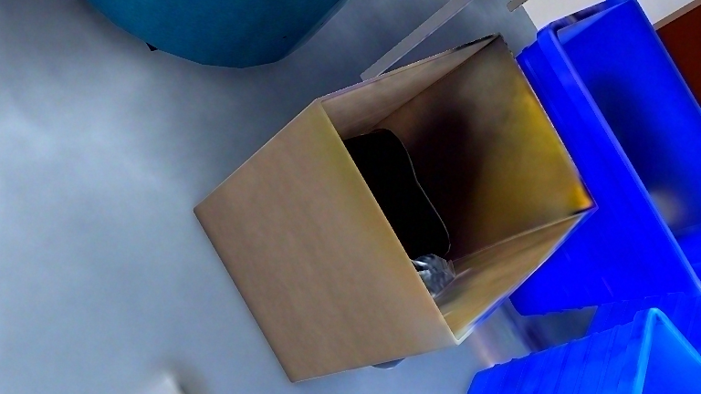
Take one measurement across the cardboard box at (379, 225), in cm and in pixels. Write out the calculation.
Actual size ≈ 55.6 cm
Edges: (245, 301), (554, 127)
Size in the image = sqrt((554 - 245)^2 + (301 - 127)^2) = 355 px
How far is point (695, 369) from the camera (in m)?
1.005
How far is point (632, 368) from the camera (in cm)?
89.8
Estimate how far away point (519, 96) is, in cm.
103.5
